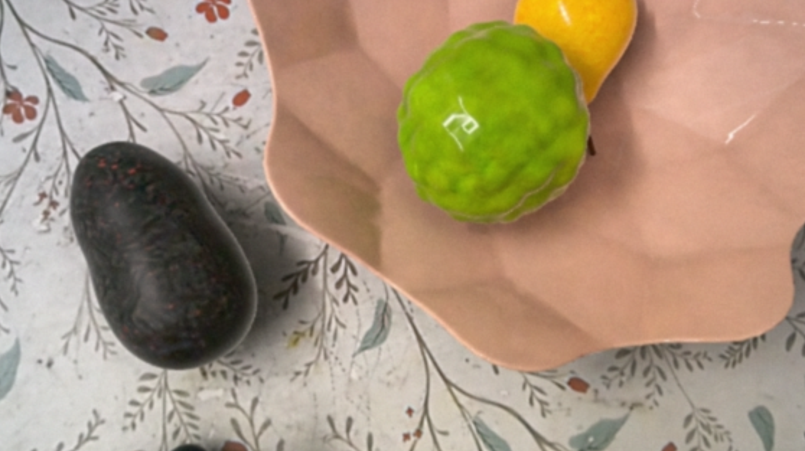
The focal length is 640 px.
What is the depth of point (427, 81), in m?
0.23
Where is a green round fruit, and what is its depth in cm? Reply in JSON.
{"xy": [508, 113], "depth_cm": 22.1}
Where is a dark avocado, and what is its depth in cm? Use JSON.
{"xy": [146, 277], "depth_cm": 21.9}
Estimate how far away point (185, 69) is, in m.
0.29
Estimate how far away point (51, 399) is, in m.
0.26
